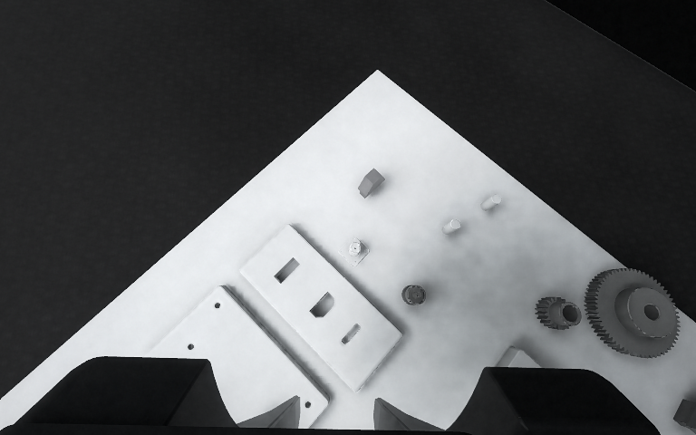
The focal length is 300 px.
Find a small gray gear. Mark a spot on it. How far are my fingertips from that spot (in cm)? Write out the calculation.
Where the fingertips would meet: at (337, 404), depth ≈ 14.2 cm
Small gray gear: at (560, 314), depth ≈ 20.3 cm
Forward = object depth − fingertip depth = 20.3 − 14.2 = 6.1 cm
Right of the fingertips ≈ 15.1 cm
Down from the fingertips ≈ -2.3 cm
Total distance = √(forward² + right² + down²) = √(6.1² + 15.1² + (-2.3)²) = 16.4 cm
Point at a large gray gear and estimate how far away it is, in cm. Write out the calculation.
Pixel: (616, 301)
Opposite edges: (623, 354), (640, 271)
Apparent size = √((640 − 623)² + (354 − 271)²) = 85 px
Real size ≈ 6.3 cm
Depth = focal length × real size ÷ apparent size = 300 × 6.3 ÷ 85 = 22.2 cm
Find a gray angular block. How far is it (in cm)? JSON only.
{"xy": [367, 187], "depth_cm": 22.4}
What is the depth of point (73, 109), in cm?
26.1
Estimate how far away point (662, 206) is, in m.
0.257
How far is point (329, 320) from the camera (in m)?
0.208
